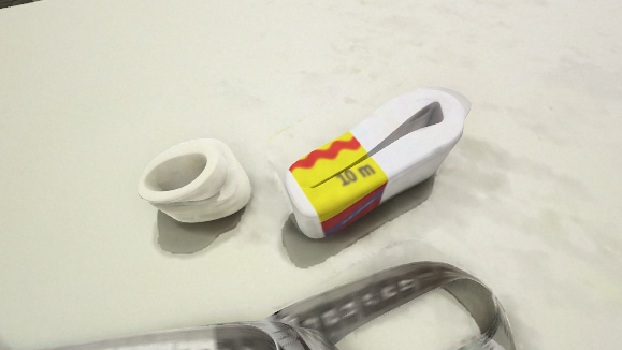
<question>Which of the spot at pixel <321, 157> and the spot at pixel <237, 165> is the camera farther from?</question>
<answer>The spot at pixel <237, 165></answer>
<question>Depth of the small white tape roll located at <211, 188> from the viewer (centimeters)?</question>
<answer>12.7 cm</answer>
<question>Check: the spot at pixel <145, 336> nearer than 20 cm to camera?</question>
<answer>Yep</answer>
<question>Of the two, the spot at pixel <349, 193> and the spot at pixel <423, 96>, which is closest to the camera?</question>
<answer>The spot at pixel <349, 193></answer>
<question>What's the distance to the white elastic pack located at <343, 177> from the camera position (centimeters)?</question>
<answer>11.6 cm</answer>
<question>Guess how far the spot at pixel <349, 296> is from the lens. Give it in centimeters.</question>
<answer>12.5 cm</answer>
